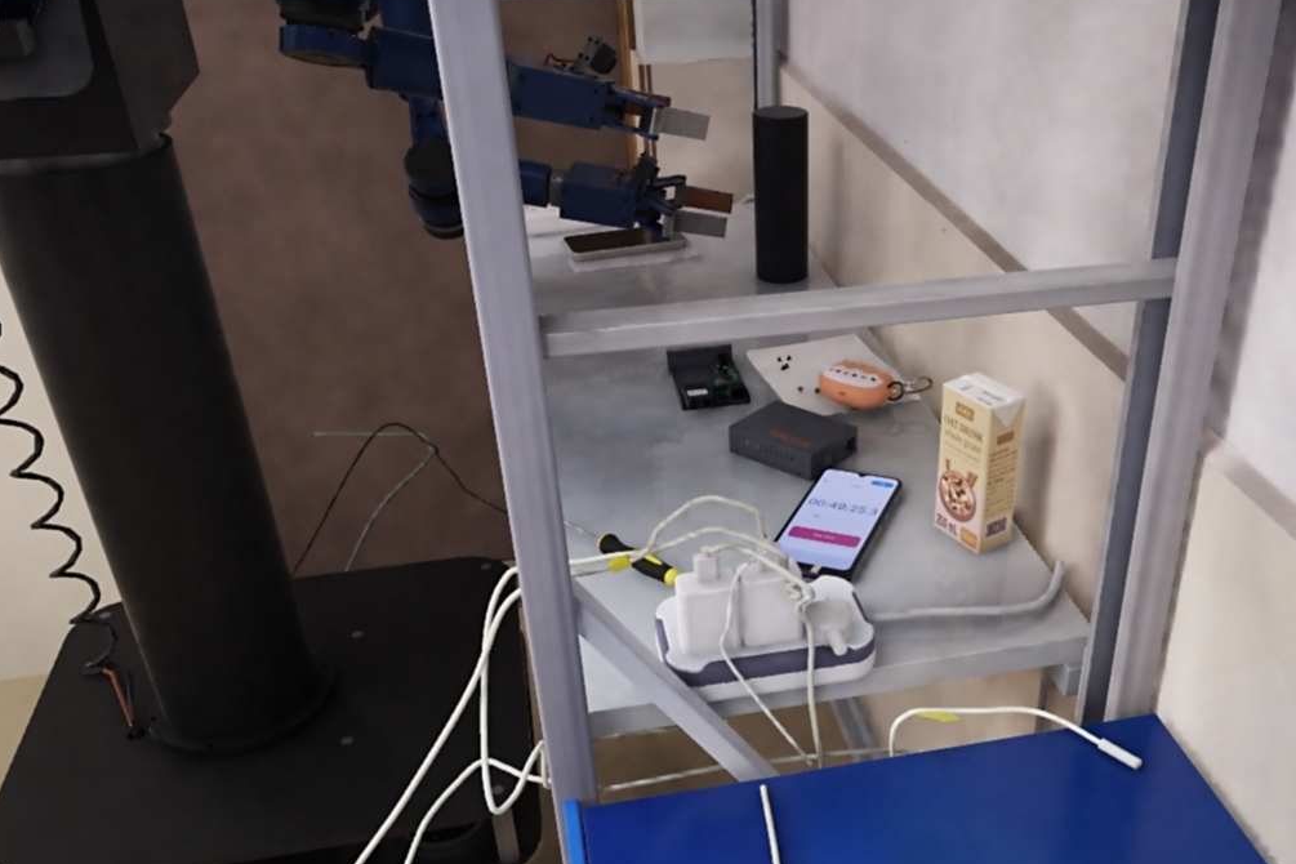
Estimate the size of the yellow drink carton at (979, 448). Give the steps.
Physical size ≈ 14.1 cm
Edge pixels: (973, 551), (985, 375)
Size in the image = sqrt((985 - 973)^2 + (551 - 375)^2) = 176 px
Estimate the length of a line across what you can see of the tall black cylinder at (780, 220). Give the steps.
Physical size ≈ 15.5 cm
Edge pixels: (780, 152), (780, 283)
Size in the image = 283 - 152 = 131 px
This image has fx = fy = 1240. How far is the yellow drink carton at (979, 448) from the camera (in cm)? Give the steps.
Distance from the camera = focal length * physical size / size in the image = 1240 * 14.1 / 176 = 99.3 cm
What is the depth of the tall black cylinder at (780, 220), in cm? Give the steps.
Distance from the camera = focal length * physical size / size in the image = 1240 * 15.5 / 131 = 146.7 cm
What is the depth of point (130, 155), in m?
1.022
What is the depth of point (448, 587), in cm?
155.4
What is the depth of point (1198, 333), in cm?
71.5
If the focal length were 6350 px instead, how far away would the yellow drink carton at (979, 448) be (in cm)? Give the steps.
Distance from the camera = focal length * physical size / size in the image = 6350 * 14.1 / 176 = 508.7 cm
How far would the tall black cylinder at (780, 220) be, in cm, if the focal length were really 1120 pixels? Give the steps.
Distance from the camera = focal length * physical size / size in the image = 1120 * 15.5 / 131 = 132.5 cm
